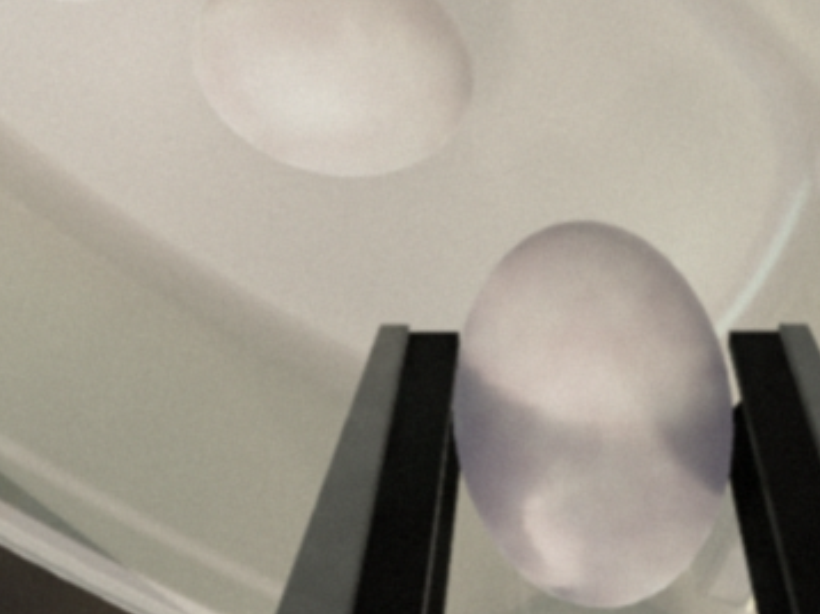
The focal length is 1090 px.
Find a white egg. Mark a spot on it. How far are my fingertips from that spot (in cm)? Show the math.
Where the fingertips would meet: at (592, 379), depth ≈ 16.9 cm
White egg: at (598, 424), depth ≈ 14.4 cm
Ahead = object depth - fingertip depth = 14.4 - 16.9 = -2.5 cm
Right of the fingertips ≈ 0.0 cm
Down from the fingertips ≈ 0.1 cm
Total distance = √(ahead² + right² + down²) = √((-2.5)² + 0.0² + 0.1²) = 2.5 cm
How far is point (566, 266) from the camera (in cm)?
15.2
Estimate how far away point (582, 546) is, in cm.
14.8
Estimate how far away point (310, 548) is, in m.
0.12
